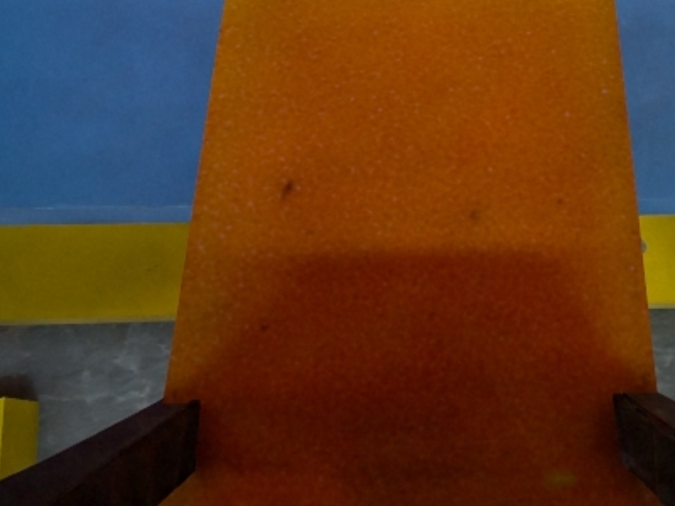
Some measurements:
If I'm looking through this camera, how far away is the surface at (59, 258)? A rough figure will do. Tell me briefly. Maybe 31cm.
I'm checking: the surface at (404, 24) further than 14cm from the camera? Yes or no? no
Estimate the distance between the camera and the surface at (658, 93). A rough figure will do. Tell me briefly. 16cm or so.
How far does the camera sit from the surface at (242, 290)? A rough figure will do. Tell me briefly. Close to 8cm.
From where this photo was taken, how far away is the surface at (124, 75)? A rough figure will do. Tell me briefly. Roughly 19cm.
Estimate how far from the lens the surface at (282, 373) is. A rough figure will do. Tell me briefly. Roughly 7cm from the viewpoint.
